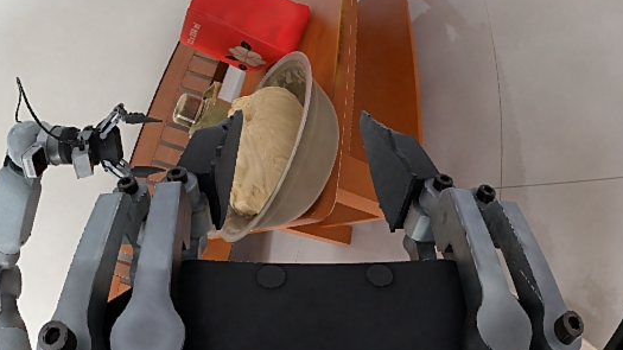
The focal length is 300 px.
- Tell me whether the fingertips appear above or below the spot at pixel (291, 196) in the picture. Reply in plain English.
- In the picture, the fingertips are above the spot at pixel (291, 196).
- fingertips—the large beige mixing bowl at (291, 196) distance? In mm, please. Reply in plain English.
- Around 192 mm to the large beige mixing bowl at (291, 196).
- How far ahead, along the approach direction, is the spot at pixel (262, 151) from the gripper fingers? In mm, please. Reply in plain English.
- Something like 190 mm.
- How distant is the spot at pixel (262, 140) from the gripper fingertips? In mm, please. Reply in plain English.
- 231 mm from the fingertips.
